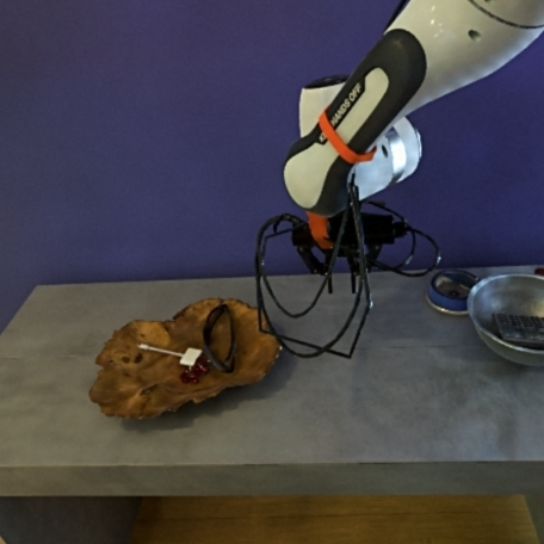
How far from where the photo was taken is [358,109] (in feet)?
1.646

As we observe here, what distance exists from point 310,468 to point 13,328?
67.4 centimetres

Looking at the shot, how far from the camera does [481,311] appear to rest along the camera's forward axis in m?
0.912

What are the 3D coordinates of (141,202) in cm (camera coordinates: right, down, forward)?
(-25.9, -13.9, 104.9)

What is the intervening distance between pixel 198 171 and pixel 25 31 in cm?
36.1

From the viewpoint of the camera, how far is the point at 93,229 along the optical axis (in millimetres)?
1094

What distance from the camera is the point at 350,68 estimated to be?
87.0 centimetres

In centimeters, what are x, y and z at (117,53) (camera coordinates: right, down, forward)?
(-25.9, -36.8, 87.7)

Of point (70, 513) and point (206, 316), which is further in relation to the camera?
point (70, 513)

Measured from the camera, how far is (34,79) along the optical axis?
0.912 metres

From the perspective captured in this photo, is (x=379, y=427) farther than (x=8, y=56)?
No

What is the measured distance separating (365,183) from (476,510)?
3.935ft

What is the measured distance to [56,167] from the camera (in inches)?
39.85

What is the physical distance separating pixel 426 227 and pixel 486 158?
177 mm

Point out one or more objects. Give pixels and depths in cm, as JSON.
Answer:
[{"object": "blue masking tape", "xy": [473, 279], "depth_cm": 98.6}, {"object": "wooden plate", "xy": [147, 384], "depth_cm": 88.0}, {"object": "black sunglasses", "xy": [205, 335], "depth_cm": 93.0}]

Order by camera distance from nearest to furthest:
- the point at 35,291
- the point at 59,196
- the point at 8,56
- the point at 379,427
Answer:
the point at 379,427 < the point at 8,56 < the point at 59,196 < the point at 35,291

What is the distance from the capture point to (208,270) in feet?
3.749

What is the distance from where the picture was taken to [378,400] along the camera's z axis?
826mm
